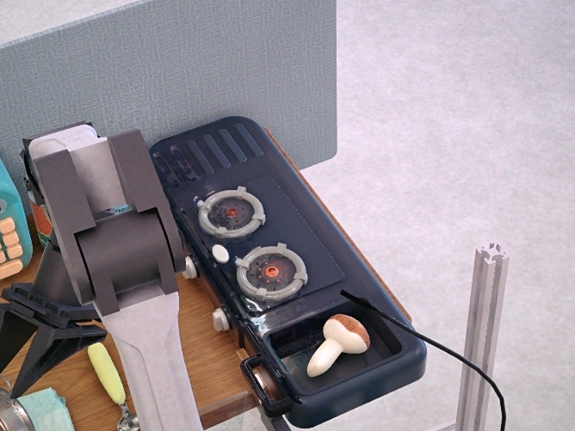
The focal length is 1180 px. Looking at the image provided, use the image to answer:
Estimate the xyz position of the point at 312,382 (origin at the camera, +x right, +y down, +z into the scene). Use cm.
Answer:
(2.7, 18.4, 130.8)

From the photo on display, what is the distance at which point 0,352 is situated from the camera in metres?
1.197

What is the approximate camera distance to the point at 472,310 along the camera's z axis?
0.988 m

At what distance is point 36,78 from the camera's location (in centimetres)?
141.7

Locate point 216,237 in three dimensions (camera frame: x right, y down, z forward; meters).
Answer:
(-0.085, 0.026, 1.418)

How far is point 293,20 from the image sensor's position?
154.7 cm

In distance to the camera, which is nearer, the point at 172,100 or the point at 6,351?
the point at 6,351

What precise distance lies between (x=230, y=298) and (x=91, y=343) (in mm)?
191

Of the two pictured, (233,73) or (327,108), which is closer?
(233,73)

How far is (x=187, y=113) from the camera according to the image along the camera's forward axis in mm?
1566

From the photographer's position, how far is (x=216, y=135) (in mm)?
1556

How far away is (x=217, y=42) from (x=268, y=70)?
0.331 feet

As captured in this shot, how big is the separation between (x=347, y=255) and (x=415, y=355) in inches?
6.46

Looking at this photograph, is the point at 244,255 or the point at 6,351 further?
the point at 244,255

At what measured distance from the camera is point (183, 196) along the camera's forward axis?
1.477 metres

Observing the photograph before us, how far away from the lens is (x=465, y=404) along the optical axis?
108.7 cm

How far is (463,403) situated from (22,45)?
0.667 meters

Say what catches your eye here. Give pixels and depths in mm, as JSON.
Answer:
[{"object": "spoon", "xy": [99, 354], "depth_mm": 1343}]
